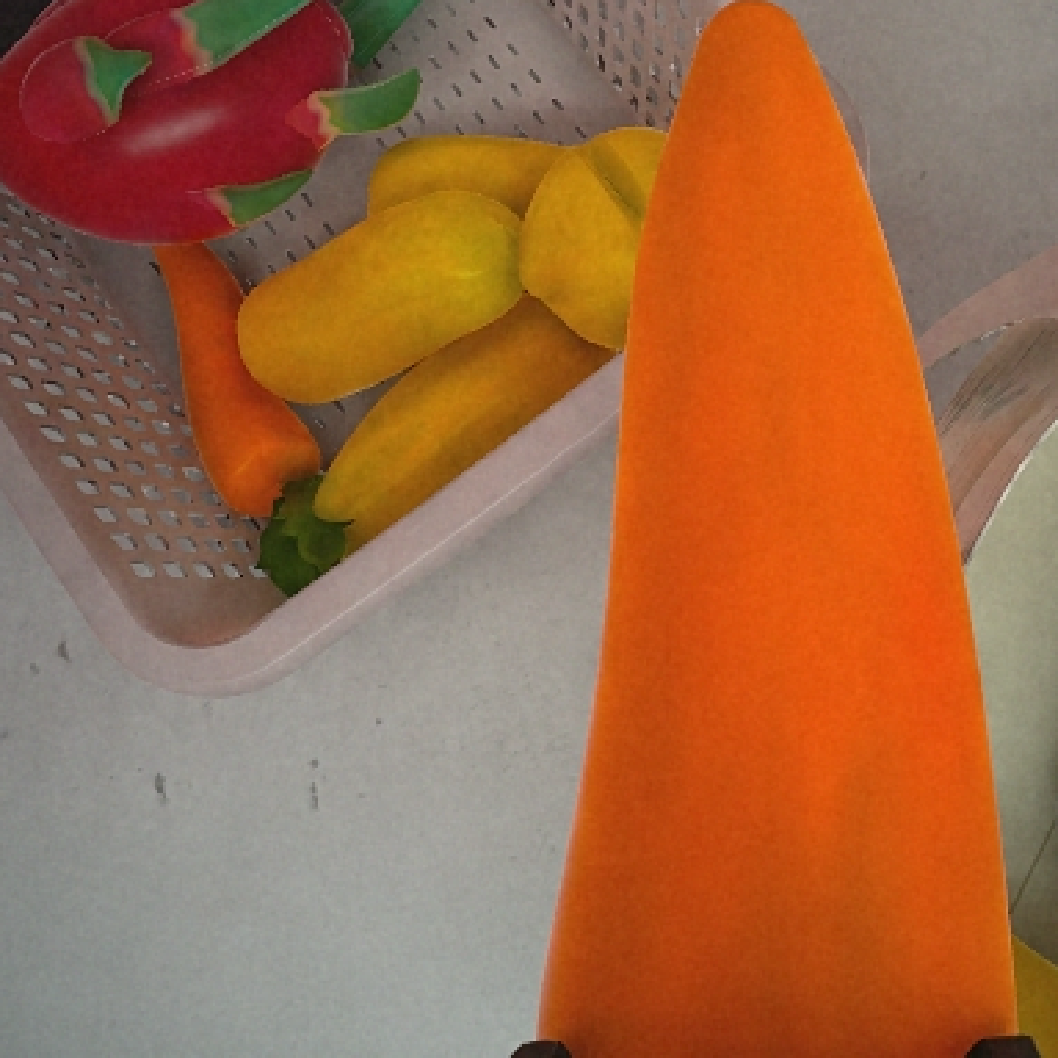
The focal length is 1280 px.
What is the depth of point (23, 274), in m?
0.439
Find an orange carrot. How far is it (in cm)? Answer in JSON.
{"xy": [796, 791], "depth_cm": 9.3}
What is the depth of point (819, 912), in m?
0.090
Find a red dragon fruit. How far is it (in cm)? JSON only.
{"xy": [230, 67], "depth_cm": 41.1}
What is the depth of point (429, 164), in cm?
44.0
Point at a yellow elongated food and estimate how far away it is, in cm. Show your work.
Position in the image: (448, 255)
Endpoints: (348, 229), (419, 359)
Size in pixels = √((419 - 348)² + (359 - 229)²) = 148 px
Real size ≈ 4.8 cm
Distance from the camera = focal length × real size / size in pixels = 1280 × 4.8 / 148 = 41.5 cm
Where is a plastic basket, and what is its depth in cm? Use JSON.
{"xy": [244, 650], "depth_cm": 35.0}
